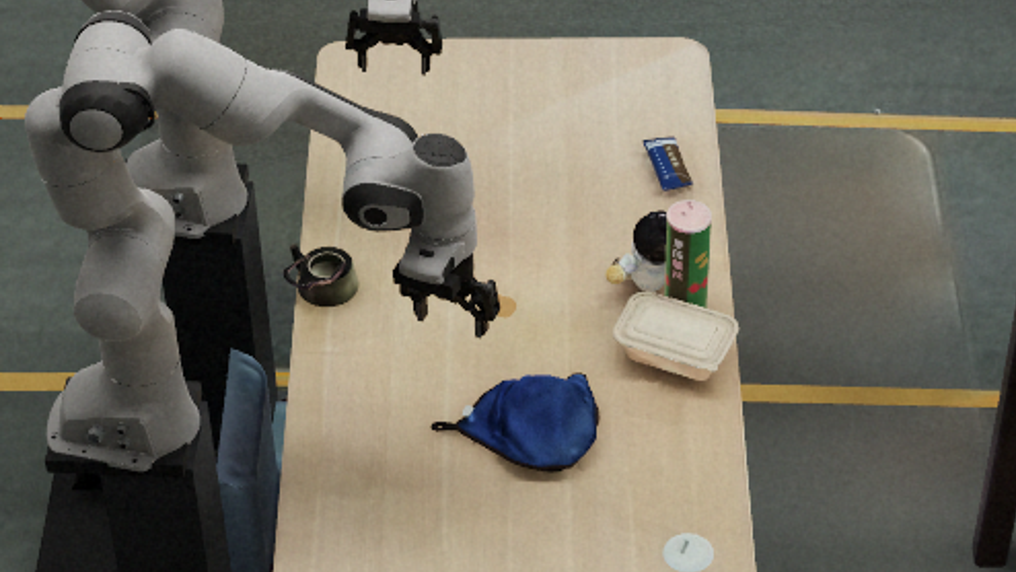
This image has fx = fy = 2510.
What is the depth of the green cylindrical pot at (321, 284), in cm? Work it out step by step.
Actual size ≈ 9.8 cm
Edges: (320, 306), (323, 247)
Size in the image = √((323 - 320)² + (306 - 247)²) = 59 px
Depth = focal length × actual size / size in the image = 2510 × 9.8 / 59 = 416.9 cm
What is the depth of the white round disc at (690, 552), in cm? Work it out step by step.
Actual size ≈ 7.4 cm
Edges: (662, 552), (713, 552)
Size in the image = 713 - 662 = 51 px
Depth = focal length × actual size / size in the image = 2510 × 7.4 / 51 = 364.2 cm
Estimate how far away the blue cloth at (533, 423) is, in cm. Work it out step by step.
Actual size ≈ 25.2 cm
Edges: (431, 428), (598, 421)
Size in the image = √((598 - 431)² + (428 - 421)²) = 167 px
Depth = focal length × actual size / size in the image = 2510 × 25.2 / 167 = 378.8 cm
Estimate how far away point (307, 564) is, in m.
3.593
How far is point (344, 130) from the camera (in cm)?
346.2
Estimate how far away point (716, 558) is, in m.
3.621
